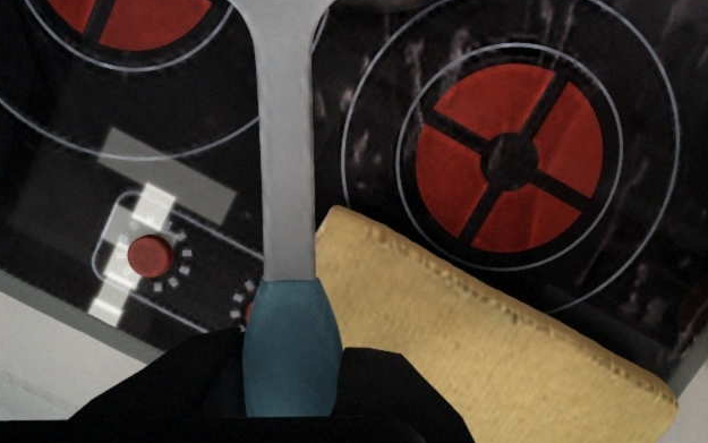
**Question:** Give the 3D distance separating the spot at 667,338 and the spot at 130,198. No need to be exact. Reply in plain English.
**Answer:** Going straight from the spot at 667,338 to the spot at 130,198 covers 16 centimeters.

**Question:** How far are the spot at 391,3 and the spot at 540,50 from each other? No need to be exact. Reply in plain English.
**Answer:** The real-world distance between the spot at 391,3 and the spot at 540,50 is approximately 4 centimeters.

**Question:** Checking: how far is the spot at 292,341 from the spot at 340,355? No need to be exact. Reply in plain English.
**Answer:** The estimated distance from the spot at 340,355 to the spot at 292,341 is 1 centimeter.

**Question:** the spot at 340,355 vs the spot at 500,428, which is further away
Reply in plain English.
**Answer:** As for the spot at 340,355 and the spot at 500,428, the farther away is the spot at 500,428.

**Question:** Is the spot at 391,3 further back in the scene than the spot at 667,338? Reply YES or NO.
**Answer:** NO

